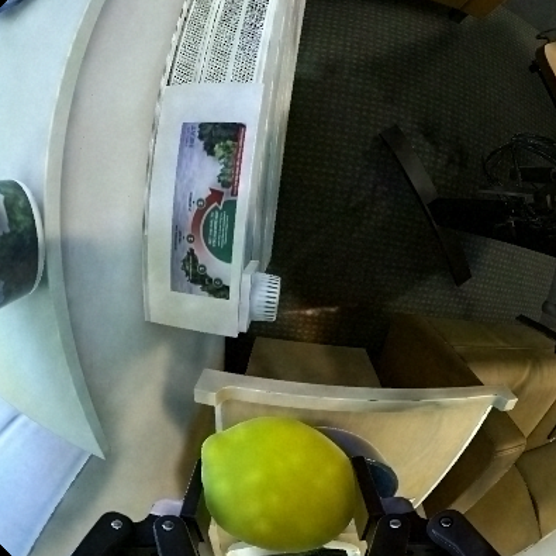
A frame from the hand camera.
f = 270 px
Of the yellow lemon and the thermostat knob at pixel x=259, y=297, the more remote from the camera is the thermostat knob.
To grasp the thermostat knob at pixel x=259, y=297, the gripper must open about 3.4 centimeters.
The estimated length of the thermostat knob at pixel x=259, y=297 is 5.9 centimeters.
